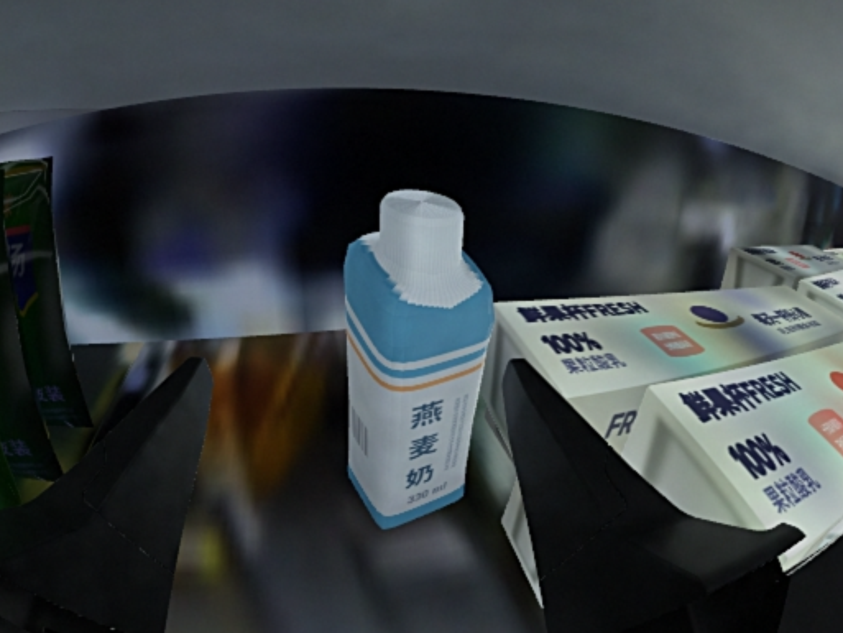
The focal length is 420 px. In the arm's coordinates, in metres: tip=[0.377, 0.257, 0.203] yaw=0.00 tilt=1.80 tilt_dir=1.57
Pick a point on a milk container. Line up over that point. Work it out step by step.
Milk container: at (424, 344)
Going straight down, the gripper lands at: (360, 589)
Offset right in the image ≈ 0.023 m
Offset up in the image ≈ 0.037 m
Image right, in the arm's axes = (cos(yaw), sin(yaw)) = (cos(0.00), sin(0.00)) = (1.000, 0.000)
Image up, in the arm's axes = (-sin(yaw), cos(yaw)) = (0.000, 1.000)
Move = offset right × image right + offset up × image up = 0.023 × (1.000, 0.000) + 0.037 × (0.000, 1.000) = (0.023, 0.037) m
Goal = tip + move = (0.377, 0.257) + (0.023, 0.037) = (0.400, 0.294) m
Distance to move = √(0.023² + 0.037²) = 0.044 m
Lined up before moving (within 0.02 m)? 0.044 ≥ 0.02, so no
